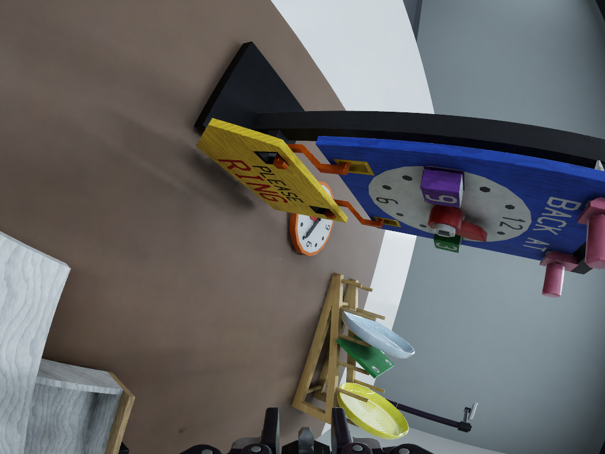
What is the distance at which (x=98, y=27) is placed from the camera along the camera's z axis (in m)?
0.19

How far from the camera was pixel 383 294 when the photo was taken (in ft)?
3.45

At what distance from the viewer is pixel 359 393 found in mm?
657

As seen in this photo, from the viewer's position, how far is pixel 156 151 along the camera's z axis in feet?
0.91

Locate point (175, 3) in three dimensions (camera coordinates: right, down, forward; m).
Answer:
(-0.131, -0.229, 0.246)

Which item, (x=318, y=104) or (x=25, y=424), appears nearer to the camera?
(x=25, y=424)

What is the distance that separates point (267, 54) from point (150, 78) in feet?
0.59

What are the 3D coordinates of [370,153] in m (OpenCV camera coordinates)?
(0.043, -0.046, 0.192)

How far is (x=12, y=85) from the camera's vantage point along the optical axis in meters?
0.15

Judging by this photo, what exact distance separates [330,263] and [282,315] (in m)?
0.17

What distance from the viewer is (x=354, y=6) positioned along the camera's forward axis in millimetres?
553

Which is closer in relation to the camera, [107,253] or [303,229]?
[107,253]

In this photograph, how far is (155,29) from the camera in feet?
0.78

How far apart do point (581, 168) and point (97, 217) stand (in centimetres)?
35.1

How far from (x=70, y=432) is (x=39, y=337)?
16.1cm

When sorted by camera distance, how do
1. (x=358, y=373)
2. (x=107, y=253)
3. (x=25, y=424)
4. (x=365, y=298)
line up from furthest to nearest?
(x=358, y=373)
(x=365, y=298)
(x=107, y=253)
(x=25, y=424)

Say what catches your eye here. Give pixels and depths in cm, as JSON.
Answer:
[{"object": "arrow sign", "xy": [244, 148], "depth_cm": 25.4}, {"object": "light blue plate", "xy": [378, 340], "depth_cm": 54.1}, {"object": "pin", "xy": [553, 279], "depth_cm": 20.5}, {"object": "purple number block", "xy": [448, 187], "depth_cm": 17.0}, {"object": "wooden plate rack", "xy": [333, 302], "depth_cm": 63.5}]

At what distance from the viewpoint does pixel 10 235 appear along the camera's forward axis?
0.17 m
